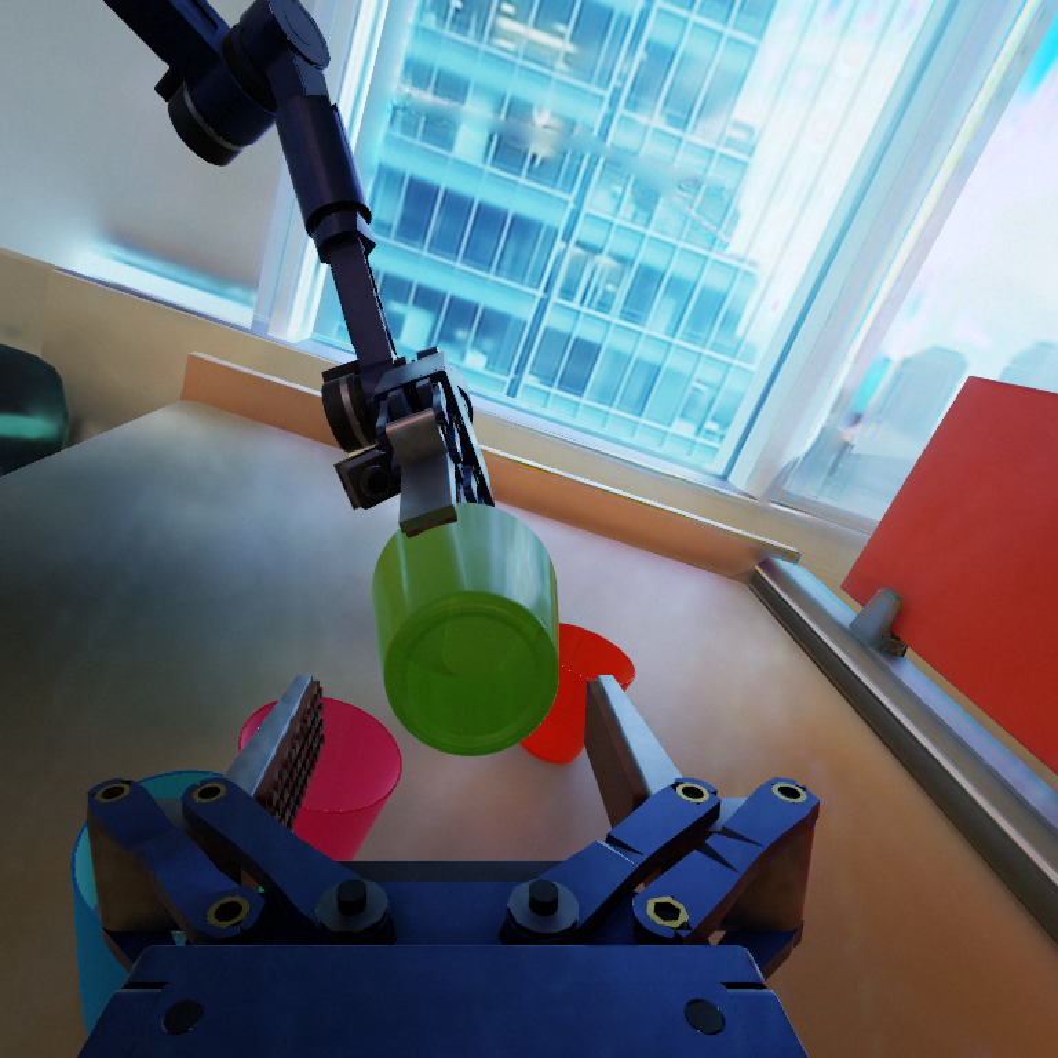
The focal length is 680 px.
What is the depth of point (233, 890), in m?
0.10
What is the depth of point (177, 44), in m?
0.60
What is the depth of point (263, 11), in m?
0.58
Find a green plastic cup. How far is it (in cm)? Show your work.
Location: (463, 690)
Edges: (376, 635), (559, 624)
Size in the image = √((559 − 376)² + (635 − 624)²) = 183 px
Actual size ≈ 5.8 cm
Distance = focal length × actual size / size in the image = 680 × 5.8 / 183 = 21.6 cm
